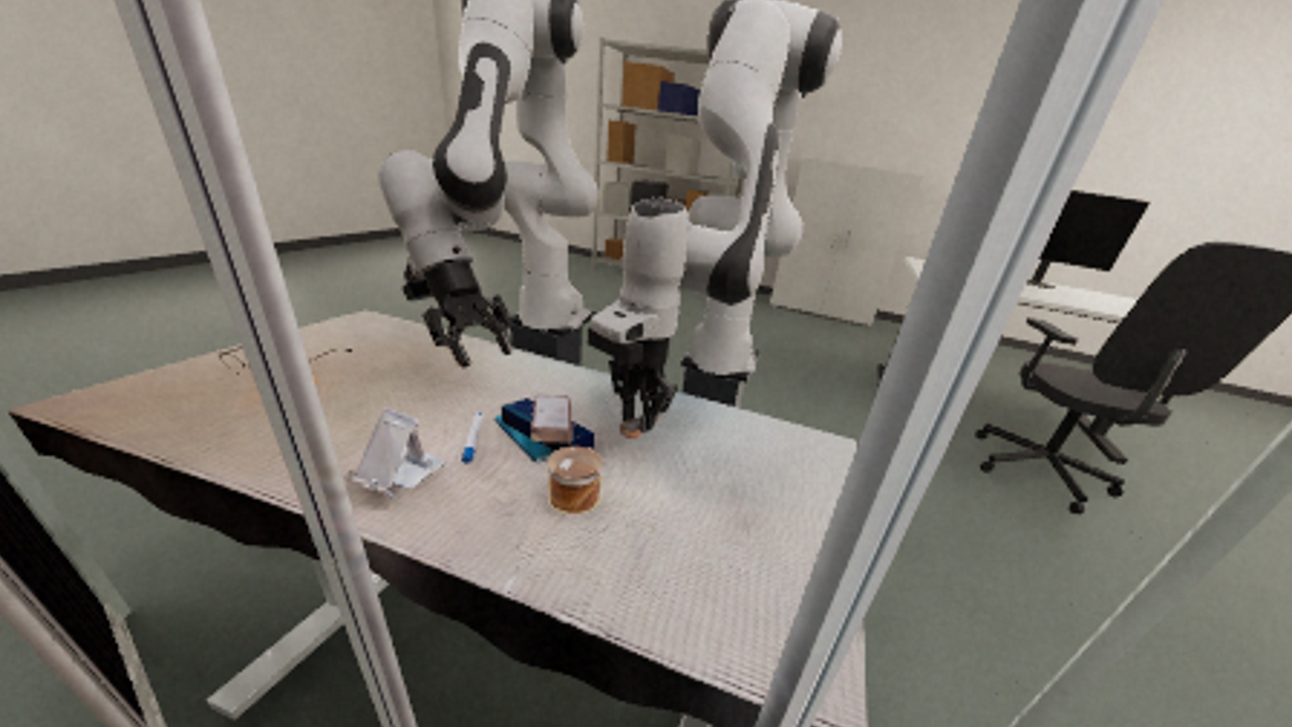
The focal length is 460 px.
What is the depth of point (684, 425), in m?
0.92
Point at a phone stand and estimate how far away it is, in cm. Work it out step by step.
Position in the image: (396, 439)
Endpoints: (381, 493), (416, 432)
Span in the image = sqrt((416 - 381)**2 + (493 - 432)**2) = 70 px
Actual span ~ 9.3 cm
Depth = focal length * actual span / span in the image = 460 * 9.3 / 70 = 61.1 cm
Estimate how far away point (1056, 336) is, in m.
1.87
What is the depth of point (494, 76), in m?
0.71
